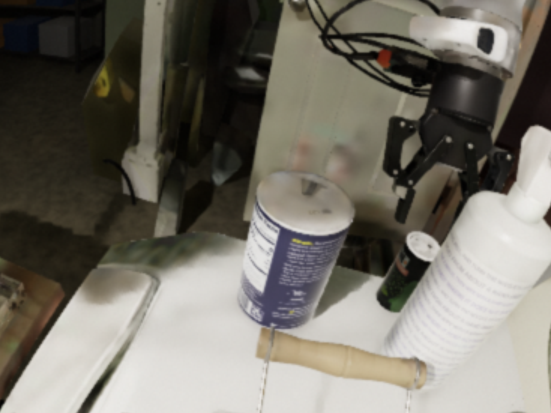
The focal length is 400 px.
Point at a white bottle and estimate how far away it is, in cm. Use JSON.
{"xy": [457, 322], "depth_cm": 27.6}
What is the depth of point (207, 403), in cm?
31.3
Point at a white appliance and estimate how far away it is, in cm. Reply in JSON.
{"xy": [44, 385], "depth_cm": 33.3}
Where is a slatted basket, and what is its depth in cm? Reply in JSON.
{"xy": [281, 352], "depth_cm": 22.2}
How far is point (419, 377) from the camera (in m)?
0.216
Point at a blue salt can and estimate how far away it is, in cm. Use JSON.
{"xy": [299, 256], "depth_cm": 31.7}
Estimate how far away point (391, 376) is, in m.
0.219
